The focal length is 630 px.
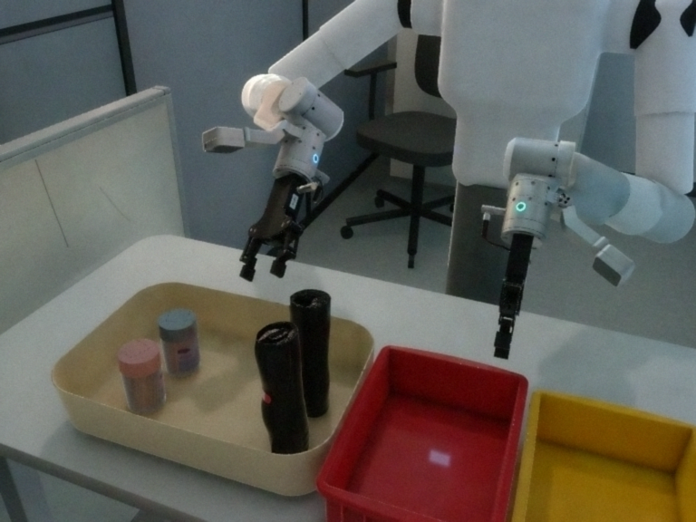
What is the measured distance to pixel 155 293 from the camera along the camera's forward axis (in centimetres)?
90.4

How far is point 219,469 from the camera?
68.5 centimetres

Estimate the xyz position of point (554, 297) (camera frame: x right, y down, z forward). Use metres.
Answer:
(0.786, 0.140, 2.406)

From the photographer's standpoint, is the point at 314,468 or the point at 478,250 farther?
the point at 478,250

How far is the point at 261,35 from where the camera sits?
86.07 inches

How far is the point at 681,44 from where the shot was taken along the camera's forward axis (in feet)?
3.156

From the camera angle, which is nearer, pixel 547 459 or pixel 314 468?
pixel 314 468

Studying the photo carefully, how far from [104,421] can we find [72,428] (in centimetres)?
8.9

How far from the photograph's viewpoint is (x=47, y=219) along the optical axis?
0.988 metres

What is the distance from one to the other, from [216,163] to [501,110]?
47.53 inches

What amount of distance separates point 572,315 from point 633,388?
151.5cm

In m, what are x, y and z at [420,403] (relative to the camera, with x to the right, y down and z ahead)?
(0.093, 0.183, 0.811)

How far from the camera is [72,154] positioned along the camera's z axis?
100.9 cm

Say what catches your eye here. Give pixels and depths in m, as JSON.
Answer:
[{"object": "jar", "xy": [144, 397], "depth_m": 0.769}]

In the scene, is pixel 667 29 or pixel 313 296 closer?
pixel 313 296

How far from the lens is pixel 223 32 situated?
1965mm

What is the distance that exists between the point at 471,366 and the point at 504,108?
520 millimetres

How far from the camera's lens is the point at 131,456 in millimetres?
733
